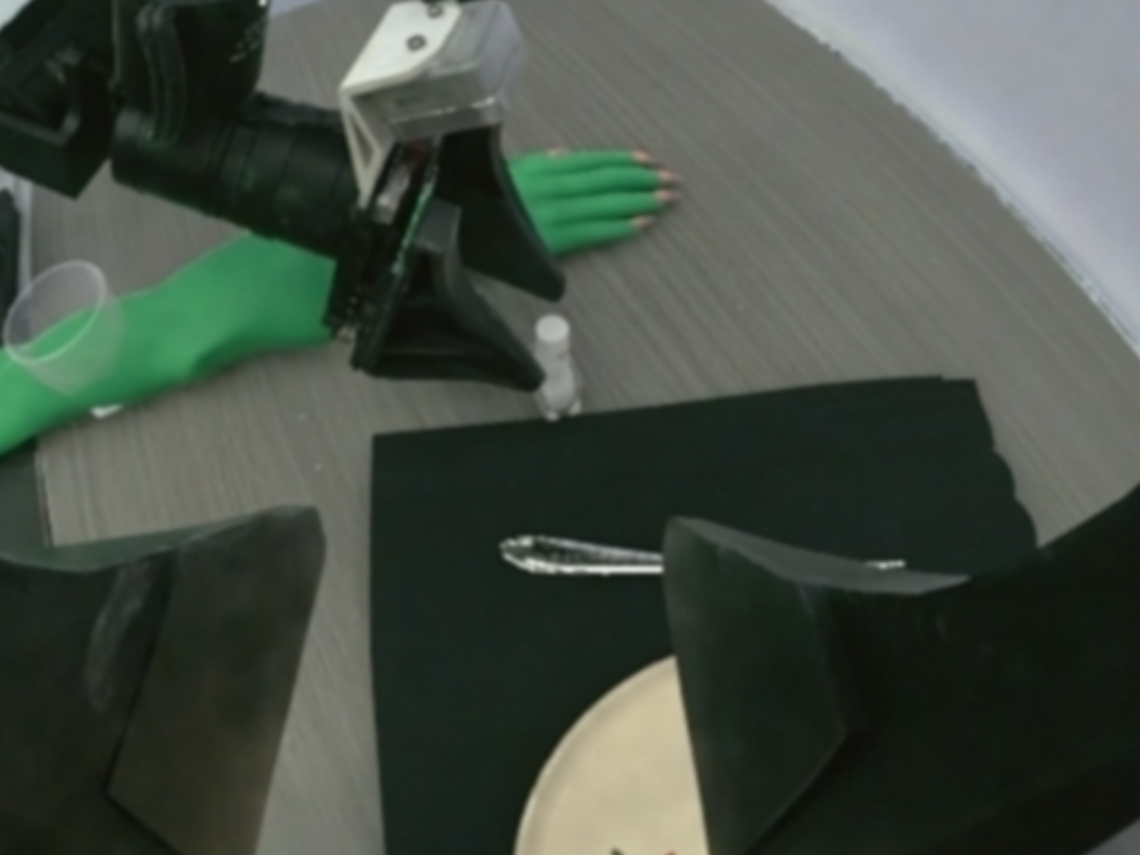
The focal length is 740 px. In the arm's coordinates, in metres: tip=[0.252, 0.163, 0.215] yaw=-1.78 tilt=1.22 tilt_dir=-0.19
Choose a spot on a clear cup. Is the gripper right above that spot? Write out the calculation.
Clear cup: at (37, 305)
Where the gripper would land: (533, 695)
Offset right in the picture ~ -0.296 m
Offset up in the picture ~ 0.195 m
Picture right, in the arm's axes = (cos(yaw), sin(yaw)) = (cos(-1.78), sin(-1.78)) = (-0.208, -0.978)
Picture up, in the arm's axes = (-sin(yaw), cos(yaw)) = (0.978, -0.208)
Move = offset right * picture right + offset up * picture up = -0.296 * (-0.208, -0.978) + 0.195 * (0.978, -0.208) = (0.252, 0.249) m
Target = tip + move = (0.252, 0.163) + (0.252, 0.249) = (0.504, 0.412) m
Distance to move = sqrt(0.252**2 + 0.249**2) = 0.354 m
Lined up (within 0.02 m)? 0.354 >= 0.02, so no
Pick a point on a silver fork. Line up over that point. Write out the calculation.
Silver fork: at (556, 561)
Where the gripper would land: (533, 695)
Offset right in the picture ~ 0.012 m
Offset up in the picture ~ 0.065 m
Picture right, in the arm's axes = (cos(yaw), sin(yaw)) = (cos(-1.78), sin(-1.78)) = (-0.208, -0.978)
Picture up, in the arm's axes = (-sin(yaw), cos(yaw)) = (0.978, -0.208)
Move = offset right * picture right + offset up * picture up = 0.012 * (-0.208, -0.978) + 0.065 * (0.978, -0.208) = (0.061, -0.025) m
Target = tip + move = (0.252, 0.163) + (0.061, -0.025) = (0.313, 0.138) m
Distance to move = sqrt(0.061**2 + (-0.025)**2) = 0.066 m
Lined up already (within 0.02 m)? 0.066 >= 0.02, so no
